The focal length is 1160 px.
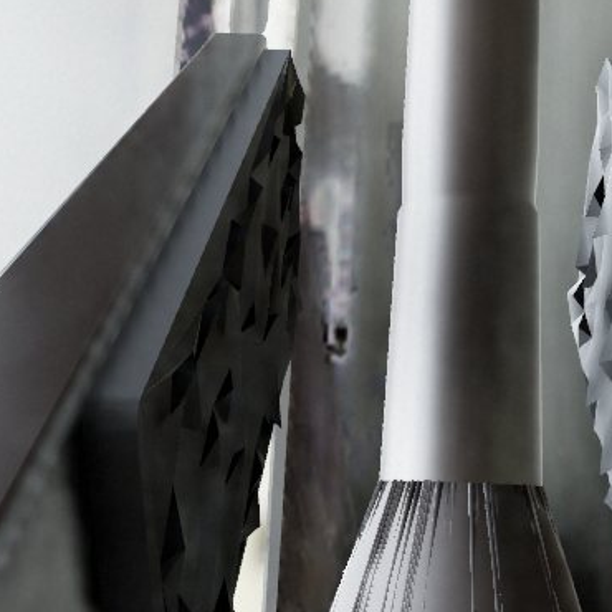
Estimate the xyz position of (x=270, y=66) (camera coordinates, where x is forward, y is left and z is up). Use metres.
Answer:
(0.082, 0.002, 0.016)

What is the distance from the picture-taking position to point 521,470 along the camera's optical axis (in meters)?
0.096

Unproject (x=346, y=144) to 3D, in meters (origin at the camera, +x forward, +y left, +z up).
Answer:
(0.128, -0.005, 0.018)

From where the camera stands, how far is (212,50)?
83 millimetres

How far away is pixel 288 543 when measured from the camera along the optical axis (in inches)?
4.80

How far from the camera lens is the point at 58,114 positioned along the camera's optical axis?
0.128m

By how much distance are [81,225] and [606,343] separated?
0.118ft

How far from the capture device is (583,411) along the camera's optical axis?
0.111 metres

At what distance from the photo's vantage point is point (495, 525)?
92 millimetres

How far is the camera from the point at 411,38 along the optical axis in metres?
0.106

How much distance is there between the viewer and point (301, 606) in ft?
0.393

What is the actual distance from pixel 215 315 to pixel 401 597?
0.152ft

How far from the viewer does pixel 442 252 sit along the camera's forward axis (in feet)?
0.322

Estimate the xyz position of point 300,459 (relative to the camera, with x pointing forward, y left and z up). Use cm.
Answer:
(12.3, 0.1, -1.6)
